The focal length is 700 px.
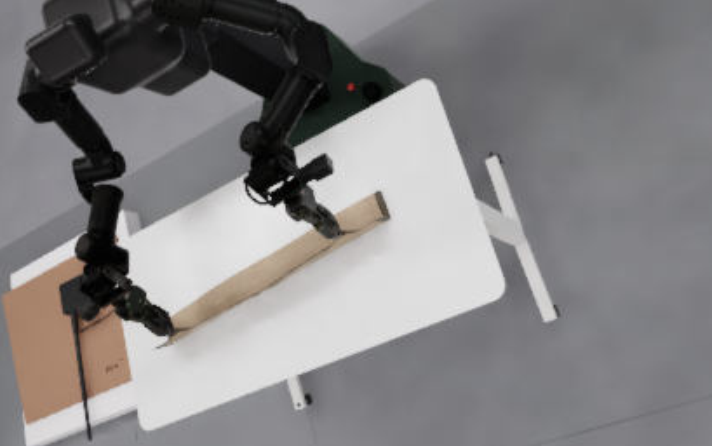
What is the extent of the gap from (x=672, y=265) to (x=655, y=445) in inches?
21.70

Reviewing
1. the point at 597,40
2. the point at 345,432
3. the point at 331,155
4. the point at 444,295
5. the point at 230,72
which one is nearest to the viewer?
the point at 444,295

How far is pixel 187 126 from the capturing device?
10.706ft

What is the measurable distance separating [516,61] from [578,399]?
3.914ft

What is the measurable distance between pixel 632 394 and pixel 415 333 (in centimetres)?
76.2

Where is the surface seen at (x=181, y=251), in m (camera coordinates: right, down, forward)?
(-0.524, 0.087, 2.113)

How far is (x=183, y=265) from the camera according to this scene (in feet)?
6.89

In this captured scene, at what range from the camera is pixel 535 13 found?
253.2 cm

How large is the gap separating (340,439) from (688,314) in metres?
1.30

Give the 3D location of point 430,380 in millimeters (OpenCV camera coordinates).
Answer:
(266, 564, 2499)

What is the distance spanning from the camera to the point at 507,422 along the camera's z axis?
2346mm

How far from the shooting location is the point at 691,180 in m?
2.19

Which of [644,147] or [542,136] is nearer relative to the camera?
[644,147]

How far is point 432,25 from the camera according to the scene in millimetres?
2726

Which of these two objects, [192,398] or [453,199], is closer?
[453,199]

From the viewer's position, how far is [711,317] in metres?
2.11

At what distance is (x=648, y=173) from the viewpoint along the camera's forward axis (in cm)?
225.9
